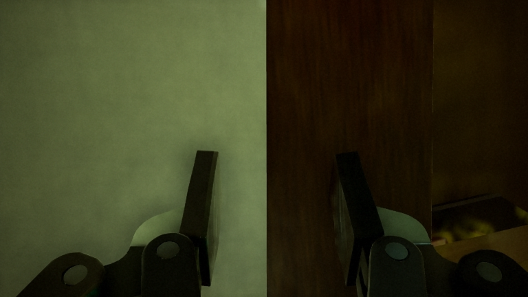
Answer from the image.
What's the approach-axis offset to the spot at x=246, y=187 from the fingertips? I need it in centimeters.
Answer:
1.5 centimeters.
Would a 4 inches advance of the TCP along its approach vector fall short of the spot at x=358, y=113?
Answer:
No.
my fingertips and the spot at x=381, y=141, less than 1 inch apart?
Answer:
No.
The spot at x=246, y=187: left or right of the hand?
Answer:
Left.
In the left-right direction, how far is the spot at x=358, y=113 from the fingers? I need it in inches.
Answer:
1.5 inches right.
